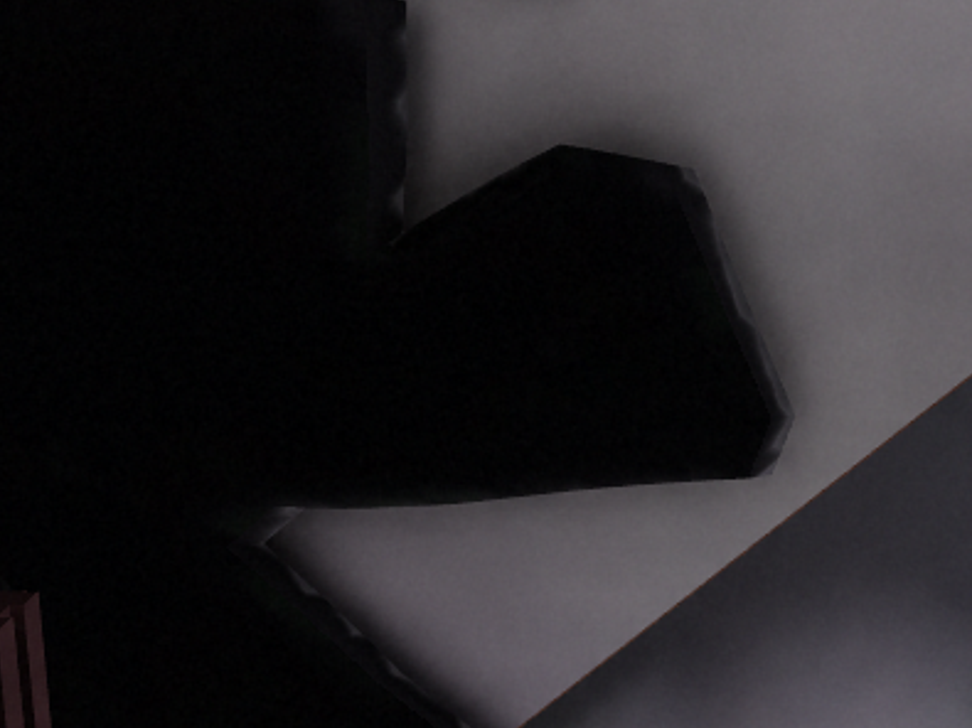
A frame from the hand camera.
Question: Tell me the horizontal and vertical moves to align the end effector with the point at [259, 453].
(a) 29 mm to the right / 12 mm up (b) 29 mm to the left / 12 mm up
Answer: (b) 29 mm to the left / 12 mm up

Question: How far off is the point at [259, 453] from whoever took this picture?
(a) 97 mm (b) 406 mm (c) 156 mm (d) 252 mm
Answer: (a) 97 mm

